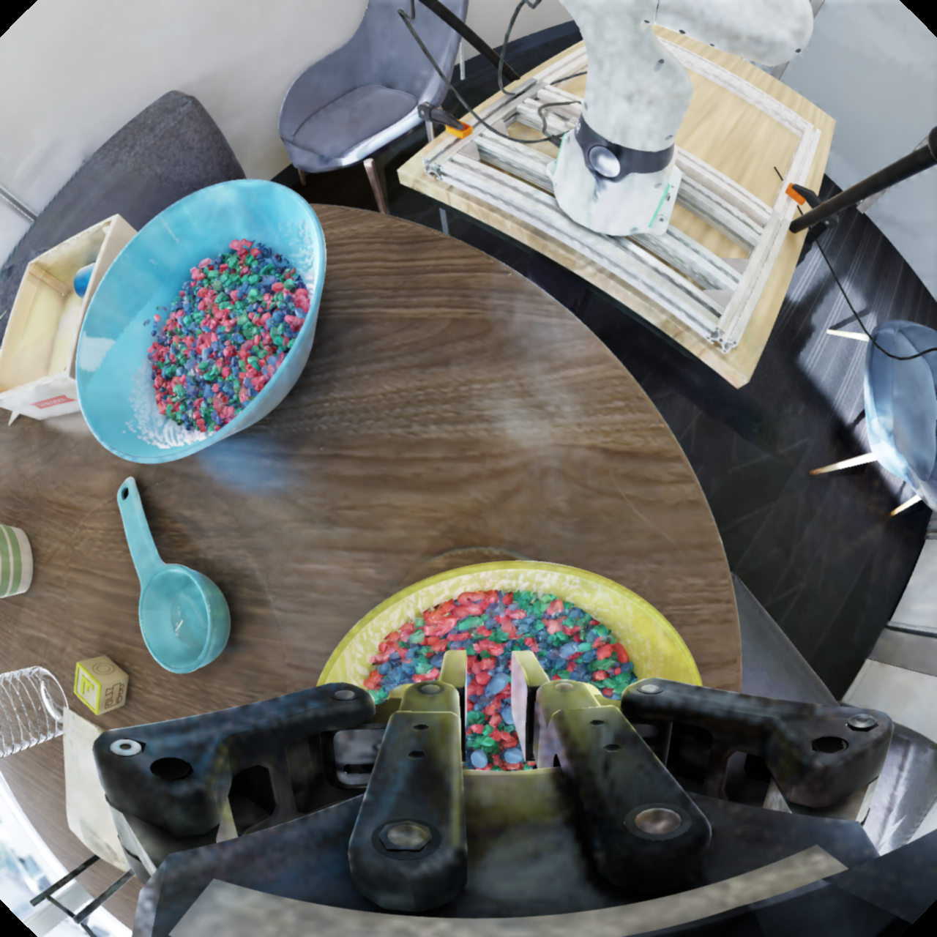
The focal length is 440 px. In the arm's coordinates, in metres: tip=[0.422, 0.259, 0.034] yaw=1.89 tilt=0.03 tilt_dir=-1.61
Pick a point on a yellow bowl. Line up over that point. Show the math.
Yellow bowl: at (627, 610)
Where the gripper would land: (486, 635)
Offset right in the picture ≈ 0.059 m
Offset up in the picture ≈ 0.013 m
Picture right, in the arm's axes = (cos(yaw), sin(yaw)) = (cos(1.89), sin(1.89)) = (-0.314, 0.949)
Picture up, in the arm's axes = (-sin(yaw), cos(yaw)) = (-0.949, -0.314)
Move = offset right · picture right + offset up · picture up = 0.059 · (-0.314, 0.949) + 0.013 · (-0.949, -0.314) = (-0.031, 0.052) m
New position = tip + move = (0.422, 0.259) + (-0.031, 0.052) = (0.391, 0.311) m
Distance to move = √((-0.031)² + 0.052²) = 0.061 m
Lined up already (within 0.02 m)? 0.061 ≥ 0.02, so no
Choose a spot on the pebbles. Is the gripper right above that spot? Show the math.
Pebbles: at (230, 305)
Where the gripper would land: (486, 635)
Offset right in the picture ≈ -0.160 m
Offset up in the picture ≈ 0.185 m
Picture right, in the arm's axes = (cos(yaw), sin(yaw)) = (cos(1.89), sin(1.89)) = (-0.314, 0.949)
Picture up, in the arm's axes = (-sin(yaw), cos(yaw)) = (-0.949, -0.314)
Move = offset right · picture right + offset up · picture up = -0.160 · (-0.314, 0.949) + 0.185 · (-0.949, -0.314) = (-0.125, -0.210) m
New position = tip + move = (0.422, 0.259) + (-0.125, -0.210) = (0.297, 0.049) m
Distance to move = √((-0.125)² + (-0.210)²) = 0.244 m
Lined up (within 0.02 m)? 0.244 ≥ 0.02, so no
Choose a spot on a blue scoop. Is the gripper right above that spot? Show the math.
Blue scoop: at (178, 600)
Where the gripper would land: (486, 635)
Offset right in the picture ≈ -0.190 m
Offset up in the picture ≈ -0.002 m
Picture right, in the arm's axes = (cos(yaw), sin(yaw)) = (cos(1.89), sin(1.89)) = (-0.314, 0.949)
Picture up, in the arm's axes = (-sin(yaw), cos(yaw)) = (-0.949, -0.314)
Move = offset right · picture right + offset up · picture up = -0.190 · (-0.314, 0.949) + (-0.002) · (-0.949, -0.314) = (0.062, -0.180) m
New position = tip + move = (0.422, 0.259) + (0.062, -0.180) = (0.484, 0.079) m
Distance to move = √(0.062² + (-0.180)²) = 0.190 m
Lined up (within 0.02 m)? 0.190 ≥ 0.02, so no
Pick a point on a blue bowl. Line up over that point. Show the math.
Blue bowl: at (114, 423)
Where the gripper would land: (486, 635)
Offset right in the picture ≈ -0.211 m
Offset up in the picture ≈ 0.101 m
Picture right, in the arm's axes = (cos(yaw), sin(yaw)) = (cos(1.89), sin(1.89)) = (-0.314, 0.949)
Picture up, in the arm's axes = (-sin(yaw), cos(yaw)) = (-0.949, -0.314)
Move = offset right · picture right + offset up · picture up = -0.211 · (-0.314, 0.949) + 0.101 · (-0.949, -0.314) = (-0.030, -0.232) m
New position = tip + move = (0.422, 0.259) + (-0.030, -0.232) = (0.392, 0.027) m
Distance to move = √((-0.030)² + (-0.232)²) = 0.234 m
Lined up already (within 0.02 m)? 0.234 ≥ 0.02, so no
